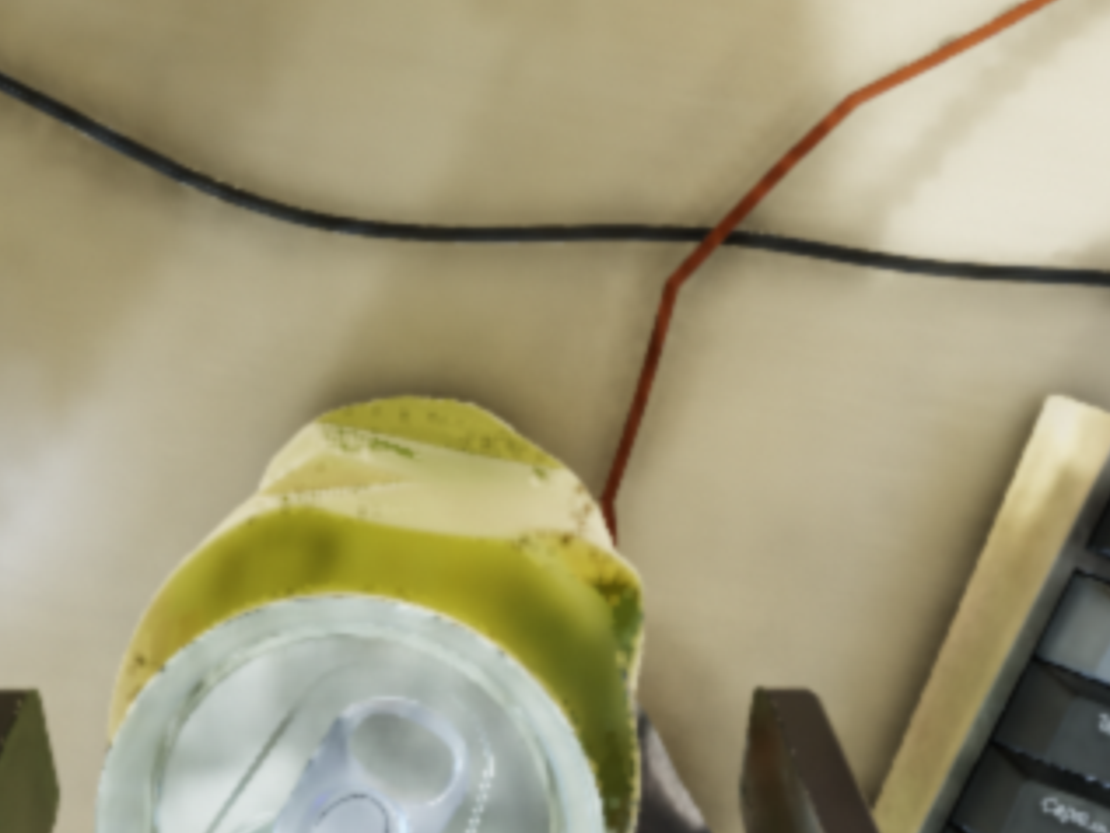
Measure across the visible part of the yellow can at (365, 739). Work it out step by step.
True size ≈ 6.0 cm
Opposite edges: (112, 704), (640, 779)
Size in the image = sqrt((640 - 112)^2 + (779 - 704)^2) = 533 px
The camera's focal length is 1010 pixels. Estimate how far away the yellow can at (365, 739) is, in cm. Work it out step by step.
Depth = focal length * true size / size in the image = 1010 * 6.0 / 533 = 11.4 cm
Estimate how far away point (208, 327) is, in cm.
21.7
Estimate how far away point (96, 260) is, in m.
0.215
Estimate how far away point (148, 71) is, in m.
0.213
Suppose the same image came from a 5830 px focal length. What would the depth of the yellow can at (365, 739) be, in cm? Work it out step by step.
Depth = focal length * true size / size in the image = 5830 * 6.0 / 533 = 65.6 cm
